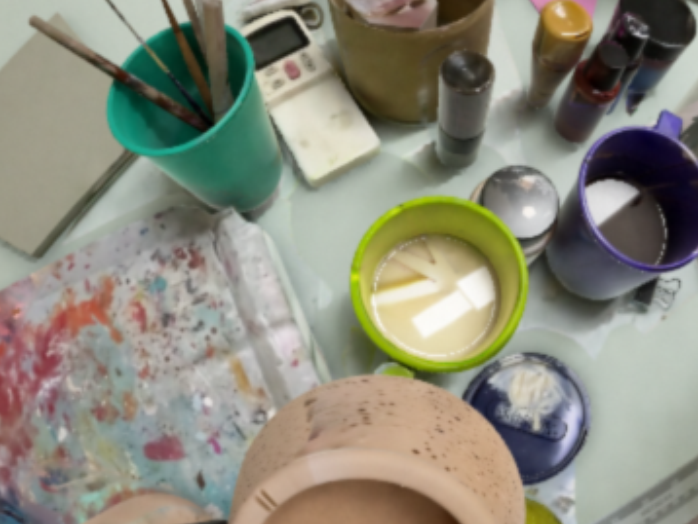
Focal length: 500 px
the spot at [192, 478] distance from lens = 12.3 inches
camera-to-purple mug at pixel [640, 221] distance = 11.0 inches
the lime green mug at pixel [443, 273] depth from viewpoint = 11.4 inches
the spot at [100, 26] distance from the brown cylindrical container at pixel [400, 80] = 13.2 inches
